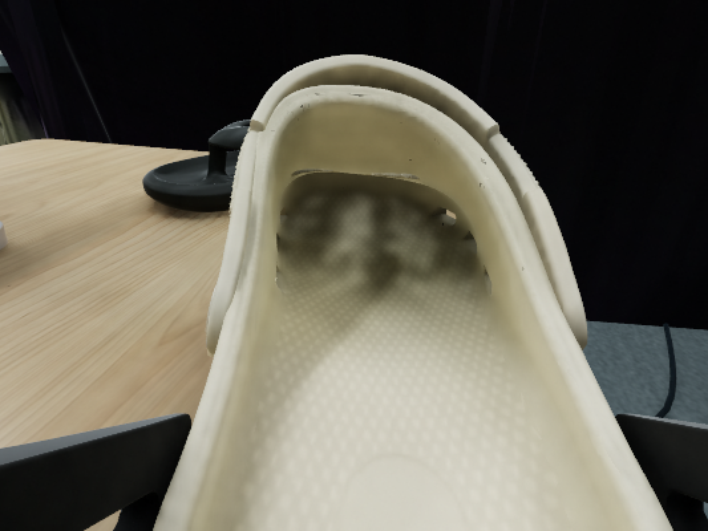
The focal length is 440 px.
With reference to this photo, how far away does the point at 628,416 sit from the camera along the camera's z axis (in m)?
0.077

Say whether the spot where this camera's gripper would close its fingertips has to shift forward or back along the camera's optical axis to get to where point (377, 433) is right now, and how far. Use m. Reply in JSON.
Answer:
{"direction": "forward", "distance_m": 0.023}

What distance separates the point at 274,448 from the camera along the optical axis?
93 mm

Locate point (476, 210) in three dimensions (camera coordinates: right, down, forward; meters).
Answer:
(0.038, -0.017, 0.135)

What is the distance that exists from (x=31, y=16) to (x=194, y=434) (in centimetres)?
161.1

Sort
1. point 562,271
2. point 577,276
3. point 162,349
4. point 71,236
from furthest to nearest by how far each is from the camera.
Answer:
point 577,276, point 71,236, point 162,349, point 562,271

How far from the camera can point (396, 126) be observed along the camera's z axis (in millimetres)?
134

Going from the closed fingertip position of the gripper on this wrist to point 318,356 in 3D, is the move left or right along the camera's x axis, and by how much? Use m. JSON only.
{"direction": "left", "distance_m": 0.019}

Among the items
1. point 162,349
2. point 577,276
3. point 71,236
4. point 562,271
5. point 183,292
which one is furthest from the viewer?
point 577,276

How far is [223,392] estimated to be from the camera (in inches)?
3.14

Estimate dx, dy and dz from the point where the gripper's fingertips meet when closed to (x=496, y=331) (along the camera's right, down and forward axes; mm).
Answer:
(36, -13, 56)

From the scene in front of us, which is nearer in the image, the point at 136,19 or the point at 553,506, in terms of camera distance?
the point at 553,506

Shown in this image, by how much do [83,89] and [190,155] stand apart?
1.297 m

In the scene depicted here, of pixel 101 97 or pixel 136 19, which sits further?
pixel 101 97

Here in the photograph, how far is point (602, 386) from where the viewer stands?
108.2 centimetres

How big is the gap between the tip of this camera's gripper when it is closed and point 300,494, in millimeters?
23

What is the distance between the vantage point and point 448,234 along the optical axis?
0.218 metres

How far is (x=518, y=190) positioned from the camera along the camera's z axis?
11.5cm

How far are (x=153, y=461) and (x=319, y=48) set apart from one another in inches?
56.58

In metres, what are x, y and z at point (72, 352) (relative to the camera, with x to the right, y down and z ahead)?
(-0.125, 0.039, 0.193)

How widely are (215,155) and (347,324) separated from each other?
27.5cm

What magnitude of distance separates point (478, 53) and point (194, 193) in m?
1.159

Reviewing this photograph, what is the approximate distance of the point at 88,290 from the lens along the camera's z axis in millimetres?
242

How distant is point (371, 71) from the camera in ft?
0.422

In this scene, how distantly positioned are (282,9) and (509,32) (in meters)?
0.648

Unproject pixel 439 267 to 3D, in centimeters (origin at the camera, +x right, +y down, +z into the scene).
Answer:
(3.7, 0.1, 19.2)
